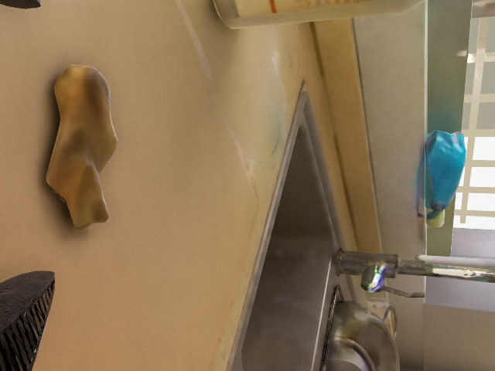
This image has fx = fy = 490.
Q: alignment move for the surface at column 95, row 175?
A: right: 0.1 inches; down: 0.6 inches
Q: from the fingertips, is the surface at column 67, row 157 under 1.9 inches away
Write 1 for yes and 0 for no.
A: 1
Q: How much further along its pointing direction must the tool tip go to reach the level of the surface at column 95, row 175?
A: about 1.2 inches
